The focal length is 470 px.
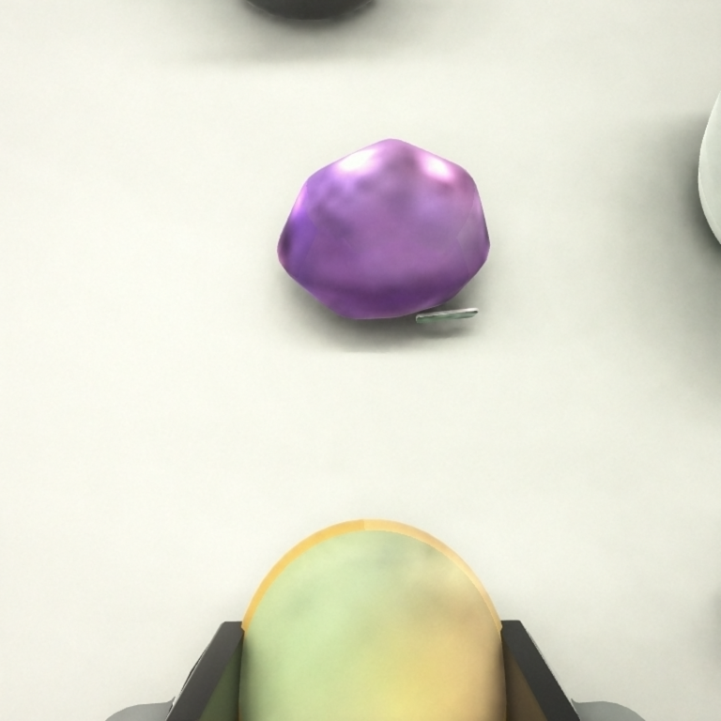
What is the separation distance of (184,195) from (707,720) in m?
0.30

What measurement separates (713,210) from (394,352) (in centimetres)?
15.1

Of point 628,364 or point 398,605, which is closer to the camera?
point 398,605

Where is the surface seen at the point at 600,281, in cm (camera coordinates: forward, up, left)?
(21.5, 3.6, -10.9)

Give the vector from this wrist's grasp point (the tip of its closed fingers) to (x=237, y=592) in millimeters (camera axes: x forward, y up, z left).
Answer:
(59, -14, 48)

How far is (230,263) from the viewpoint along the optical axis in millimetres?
217

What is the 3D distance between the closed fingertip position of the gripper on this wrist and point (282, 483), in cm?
8.2

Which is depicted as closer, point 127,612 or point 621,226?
point 127,612

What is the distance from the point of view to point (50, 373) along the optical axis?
200mm

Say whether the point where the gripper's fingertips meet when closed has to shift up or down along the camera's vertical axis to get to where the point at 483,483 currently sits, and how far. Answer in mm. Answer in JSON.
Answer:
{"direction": "up", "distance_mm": 23}

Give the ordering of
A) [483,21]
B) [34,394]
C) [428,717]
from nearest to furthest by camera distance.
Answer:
[428,717] < [34,394] < [483,21]

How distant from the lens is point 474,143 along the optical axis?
239 millimetres

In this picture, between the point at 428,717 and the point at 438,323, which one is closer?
the point at 428,717

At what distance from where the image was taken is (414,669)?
9.9 cm

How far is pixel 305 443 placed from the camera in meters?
0.19

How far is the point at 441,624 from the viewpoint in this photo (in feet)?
0.33

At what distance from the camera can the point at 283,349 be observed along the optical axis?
204 millimetres

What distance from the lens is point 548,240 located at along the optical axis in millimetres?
222

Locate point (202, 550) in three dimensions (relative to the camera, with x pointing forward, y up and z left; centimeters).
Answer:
(17.9, -7.2, 6.0)

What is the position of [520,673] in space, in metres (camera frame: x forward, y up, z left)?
(0.090, -0.060, -0.031)

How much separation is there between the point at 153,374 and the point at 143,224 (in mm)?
75

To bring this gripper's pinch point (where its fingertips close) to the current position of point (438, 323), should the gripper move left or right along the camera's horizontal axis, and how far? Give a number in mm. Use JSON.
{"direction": "right", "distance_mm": 32}

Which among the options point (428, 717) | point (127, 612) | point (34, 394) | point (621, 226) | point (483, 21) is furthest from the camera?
point (483, 21)

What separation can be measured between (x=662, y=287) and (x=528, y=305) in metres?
0.06

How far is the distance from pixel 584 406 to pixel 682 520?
55 millimetres

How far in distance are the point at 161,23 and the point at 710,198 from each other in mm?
295

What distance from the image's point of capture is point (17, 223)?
223 millimetres
